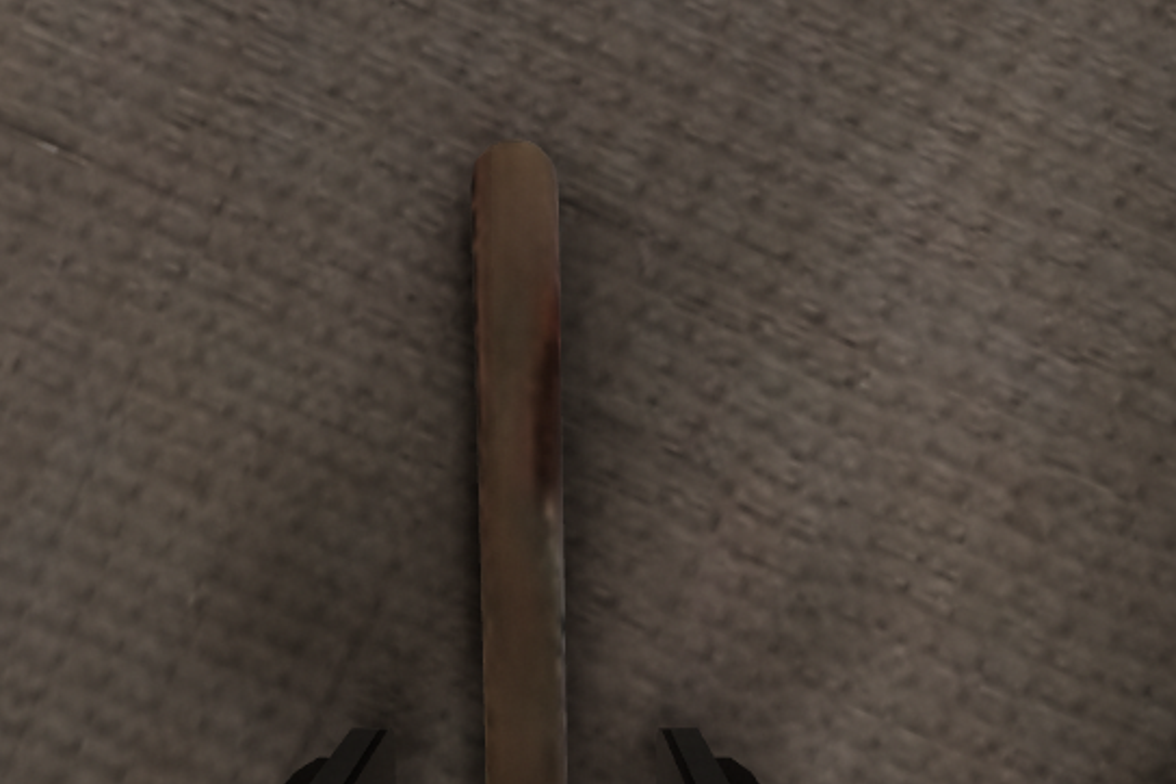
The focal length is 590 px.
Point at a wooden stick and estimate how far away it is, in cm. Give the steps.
Pixel: (531, 635)
Endpoints: (483, 650), (565, 649)
Size in the image = sqrt((565 - 483)^2 + (650 - 649)^2) = 82 px
True size: about 1.5 cm
Depth = focal length * true size / size in the image = 590 * 1.5 / 82 = 10.8 cm
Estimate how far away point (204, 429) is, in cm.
12.3
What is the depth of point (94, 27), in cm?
12.2
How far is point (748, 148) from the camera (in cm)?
12.2
